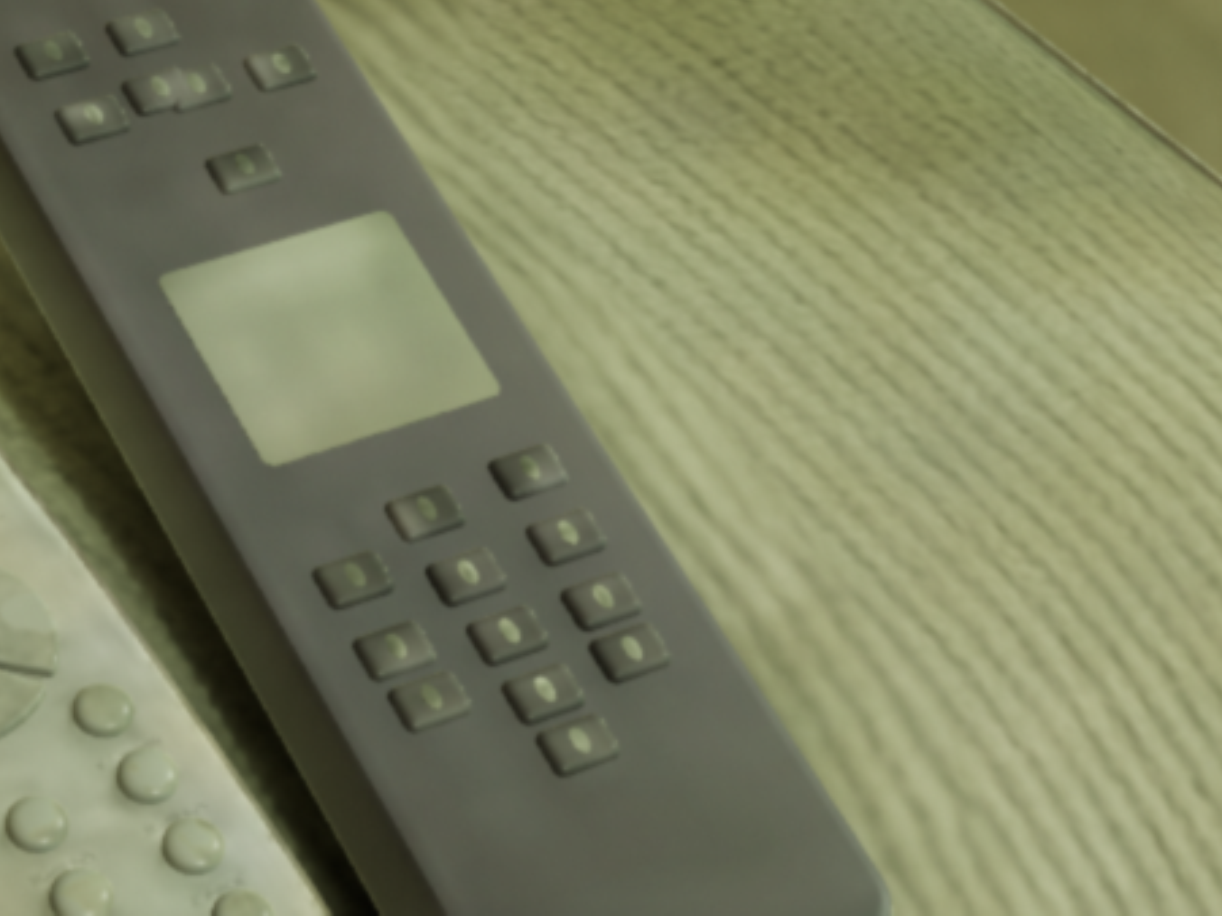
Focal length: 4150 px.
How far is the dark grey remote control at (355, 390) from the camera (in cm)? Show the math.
Physical size ≈ 5.2 cm
Endpoints: (157, 519), (503, 295)
Apparent size = √((503 - 157)² + (519 - 295)²) = 412 px
Distance = focal length × physical size / apparent size = 4150 × 5.2 / 412 = 52.4 cm
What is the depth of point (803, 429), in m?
0.540
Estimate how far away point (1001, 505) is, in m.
0.535
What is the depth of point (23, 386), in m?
0.540
